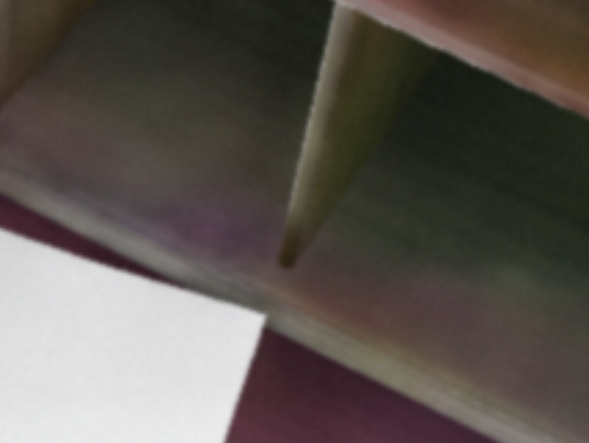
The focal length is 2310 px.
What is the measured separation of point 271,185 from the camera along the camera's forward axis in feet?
2.582

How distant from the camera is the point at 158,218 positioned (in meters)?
0.770

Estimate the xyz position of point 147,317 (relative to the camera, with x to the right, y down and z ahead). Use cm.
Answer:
(-4.7, 3.1, 74.7)

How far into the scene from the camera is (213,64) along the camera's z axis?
32.25 inches

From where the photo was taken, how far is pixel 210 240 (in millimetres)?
767

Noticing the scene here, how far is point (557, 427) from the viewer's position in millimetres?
739

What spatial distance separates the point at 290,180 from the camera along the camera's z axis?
0.790 metres

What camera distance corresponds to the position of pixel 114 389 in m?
0.728

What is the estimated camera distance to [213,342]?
0.744m

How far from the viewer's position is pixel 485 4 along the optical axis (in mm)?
670
